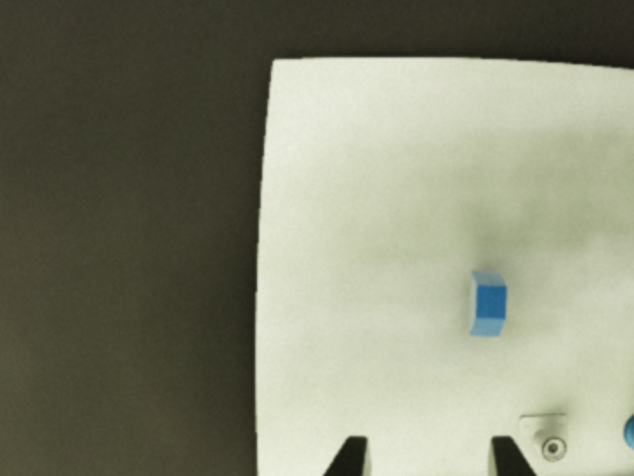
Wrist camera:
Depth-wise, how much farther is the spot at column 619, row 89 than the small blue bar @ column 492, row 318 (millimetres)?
28 millimetres
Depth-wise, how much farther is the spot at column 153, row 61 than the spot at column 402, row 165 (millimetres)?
33 millimetres
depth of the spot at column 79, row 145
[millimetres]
223 millimetres
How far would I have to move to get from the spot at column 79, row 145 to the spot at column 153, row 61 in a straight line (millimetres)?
48 millimetres
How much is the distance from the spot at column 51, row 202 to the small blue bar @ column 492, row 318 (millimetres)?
187 millimetres
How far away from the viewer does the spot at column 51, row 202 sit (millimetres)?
222 millimetres
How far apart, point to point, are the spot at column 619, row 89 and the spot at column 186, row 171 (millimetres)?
172 millimetres
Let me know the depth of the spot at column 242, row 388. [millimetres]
195 millimetres
